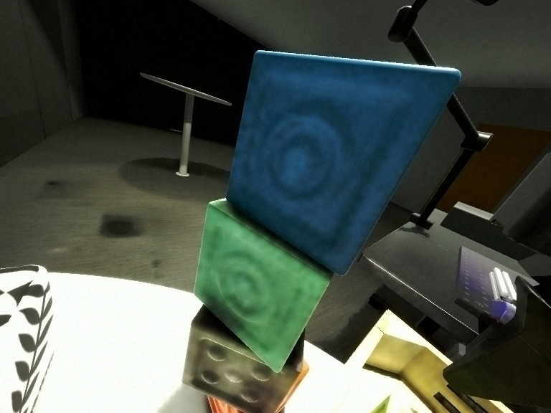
Between point 104,231 and point 491,328, which is nearer the lens? Answer in a sentence.
The nearer to the camera, of point 491,328 and point 104,231, is point 491,328.
I'm trying to figure out if point 316,93 or point 443,315 is closer to the camera. Which? Answer in a sentence.
In this photo, of point 316,93 and point 443,315, the one closer to the camera is point 316,93.
Let me know the depth of the blue block near 295,122. (in inches) Answer in a sentence.
From the lens, the blue block near 295,122 is about 2.1 inches away.
